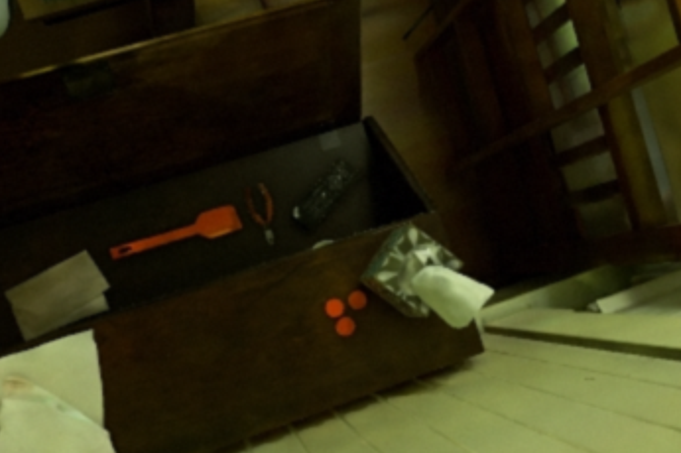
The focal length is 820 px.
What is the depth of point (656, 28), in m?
1.834
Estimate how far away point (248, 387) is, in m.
1.403
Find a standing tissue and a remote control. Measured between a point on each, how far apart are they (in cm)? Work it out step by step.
Standing tissue: at (451, 292), depth ~ 128.4 cm
Remote control: at (315, 199), depth ~ 167.7 cm
Difference across the image ~ 28.4 cm
Depth difference = 167.7 - 128.4 = 39.3 cm
Total distance = sqrt(difference across the image**2 + depth difference**2) = sqrt(28.4**2 + 39.3**2) = 48.5 cm
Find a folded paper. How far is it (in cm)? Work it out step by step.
Position in the image: (56, 300)
Edge pixels: (15, 320), (103, 276)
Span in pixels = sqrt((103 - 15)**2 + (320 - 276)**2) = 98 px
True span ~ 18.4 cm
Distance from the camera = focal length * true span / span in pixels = 820 * 18.4 / 98 = 154.0 cm
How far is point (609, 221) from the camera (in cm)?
192.5
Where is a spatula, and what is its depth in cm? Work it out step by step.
Position in the image: (209, 229)
Edge pixels: (112, 257), (238, 215)
Span in pixels = sqrt((238 - 112)**2 + (257 - 215)**2) = 133 px
True span ~ 26.1 cm
Distance from the camera = focal length * true span / span in pixels = 820 * 26.1 / 133 = 160.9 cm
